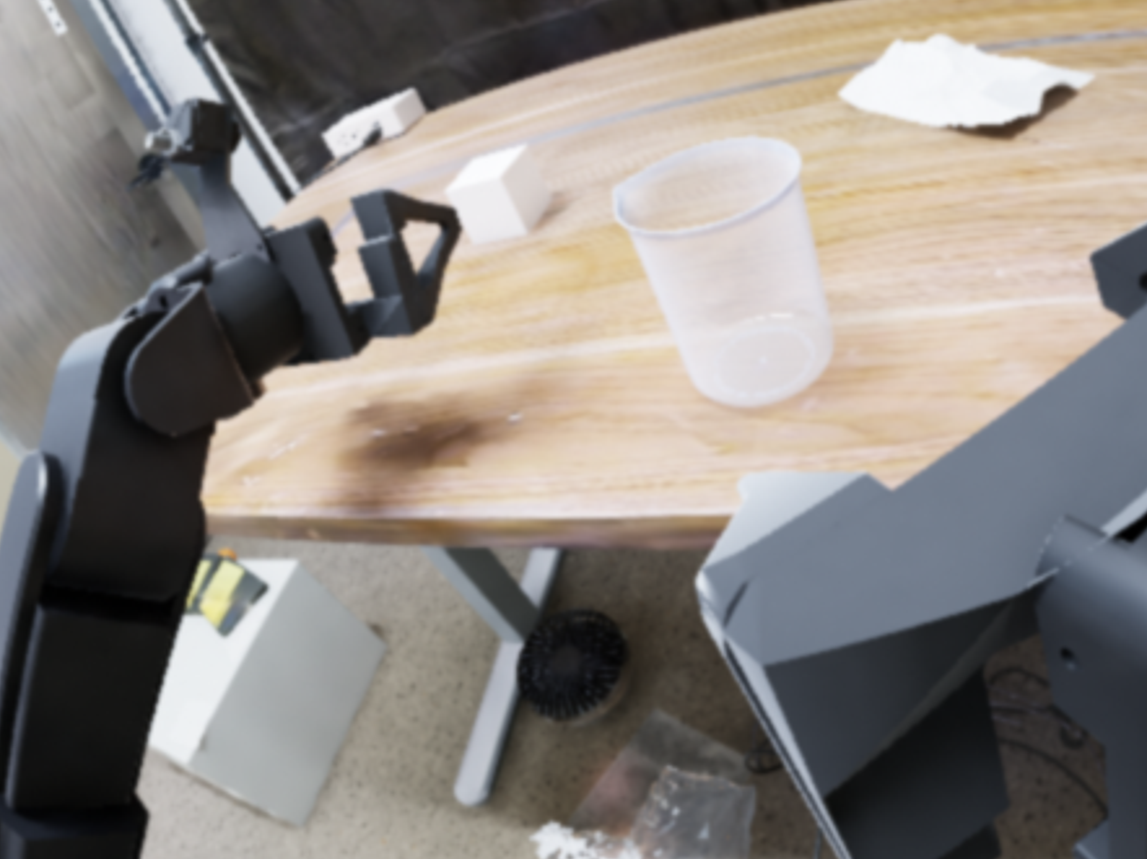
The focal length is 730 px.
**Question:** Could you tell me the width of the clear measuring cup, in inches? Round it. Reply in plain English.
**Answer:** About 3 inches.

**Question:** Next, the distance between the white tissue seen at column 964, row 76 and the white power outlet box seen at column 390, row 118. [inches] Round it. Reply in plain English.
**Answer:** Roughly 30 inches in a straight line.

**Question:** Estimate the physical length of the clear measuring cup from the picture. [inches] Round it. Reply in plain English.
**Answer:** Roughly 5 inches at its longest.

